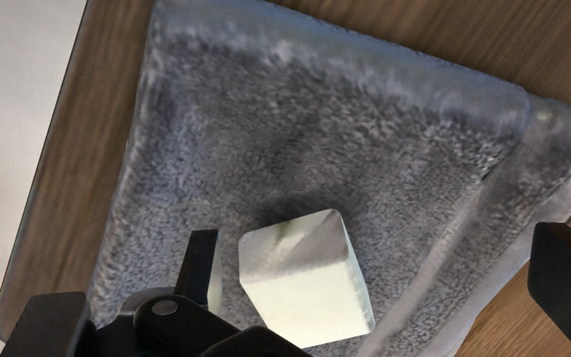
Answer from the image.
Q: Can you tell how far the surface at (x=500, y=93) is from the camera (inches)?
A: Roughly 7.9 inches from the viewpoint.
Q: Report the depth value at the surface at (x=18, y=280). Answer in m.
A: The camera is 0.256 metres from the surface at (x=18, y=280).
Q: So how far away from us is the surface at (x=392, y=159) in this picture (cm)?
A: It's roughly 20.5 centimetres from the lens.
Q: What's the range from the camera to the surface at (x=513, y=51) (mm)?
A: About 213 millimetres.
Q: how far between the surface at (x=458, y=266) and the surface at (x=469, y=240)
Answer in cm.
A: About 1.3 centimetres, straight-line.
